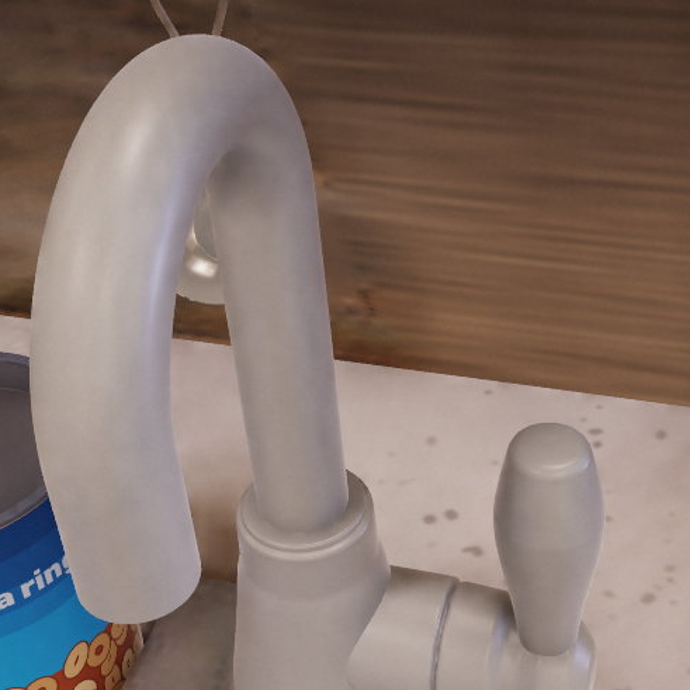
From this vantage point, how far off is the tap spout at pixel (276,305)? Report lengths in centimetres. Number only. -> 26.0
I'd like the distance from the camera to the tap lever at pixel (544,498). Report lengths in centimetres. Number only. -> 27.0
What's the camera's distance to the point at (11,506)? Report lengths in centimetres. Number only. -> 31.5
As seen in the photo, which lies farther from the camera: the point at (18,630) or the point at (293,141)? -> point at (18,630)
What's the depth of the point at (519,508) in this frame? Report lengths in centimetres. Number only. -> 27.3
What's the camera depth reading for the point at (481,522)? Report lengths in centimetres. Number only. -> 39.9
